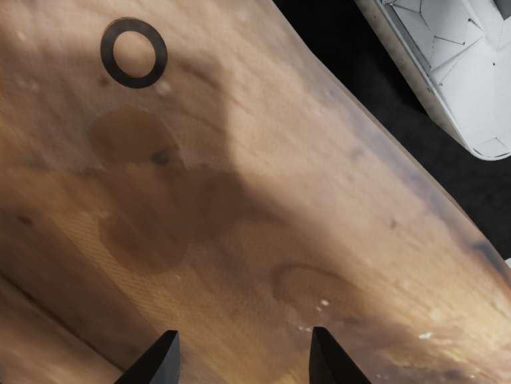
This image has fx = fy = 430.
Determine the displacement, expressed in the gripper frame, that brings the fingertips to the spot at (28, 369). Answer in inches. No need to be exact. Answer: It's 4in left, 3in down and 2in forward.
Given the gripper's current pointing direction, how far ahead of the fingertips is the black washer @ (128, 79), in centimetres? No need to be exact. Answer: That'd be 5cm.
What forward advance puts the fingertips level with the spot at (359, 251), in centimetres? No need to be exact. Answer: About 5cm.
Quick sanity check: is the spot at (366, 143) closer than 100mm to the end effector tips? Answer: Yes.
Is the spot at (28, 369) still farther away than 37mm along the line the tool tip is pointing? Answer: Yes.
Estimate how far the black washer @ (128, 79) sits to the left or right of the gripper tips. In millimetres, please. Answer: About 37mm left.
